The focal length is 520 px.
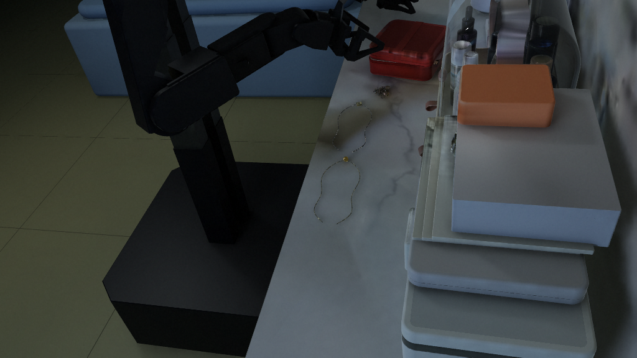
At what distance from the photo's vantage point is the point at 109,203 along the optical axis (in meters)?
2.120

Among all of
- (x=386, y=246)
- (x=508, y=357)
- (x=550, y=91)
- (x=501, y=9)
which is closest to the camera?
(x=508, y=357)

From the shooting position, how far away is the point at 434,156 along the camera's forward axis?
23.86 inches

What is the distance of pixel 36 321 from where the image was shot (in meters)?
1.709

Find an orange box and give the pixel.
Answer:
(488, 94)

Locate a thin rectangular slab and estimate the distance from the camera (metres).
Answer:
(446,165), 0.587 metres

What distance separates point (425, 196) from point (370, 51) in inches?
23.15

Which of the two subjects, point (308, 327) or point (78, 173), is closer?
point (308, 327)

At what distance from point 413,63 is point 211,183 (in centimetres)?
60.2

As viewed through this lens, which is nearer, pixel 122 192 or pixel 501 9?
pixel 501 9

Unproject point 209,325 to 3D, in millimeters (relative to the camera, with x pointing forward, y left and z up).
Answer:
(1388, 291, -391)

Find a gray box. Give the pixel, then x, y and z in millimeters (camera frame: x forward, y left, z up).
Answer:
(490, 189), at (488, -161, -10)

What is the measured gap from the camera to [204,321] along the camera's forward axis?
1.378m

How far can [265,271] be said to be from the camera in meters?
1.421

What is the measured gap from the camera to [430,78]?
1.117 metres

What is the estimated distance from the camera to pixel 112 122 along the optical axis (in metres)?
2.592

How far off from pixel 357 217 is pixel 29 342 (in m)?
1.352

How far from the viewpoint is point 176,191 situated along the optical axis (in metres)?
1.729

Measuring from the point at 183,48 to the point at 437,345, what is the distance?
0.969m

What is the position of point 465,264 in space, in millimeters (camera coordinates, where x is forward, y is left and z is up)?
(492, -139, -81)
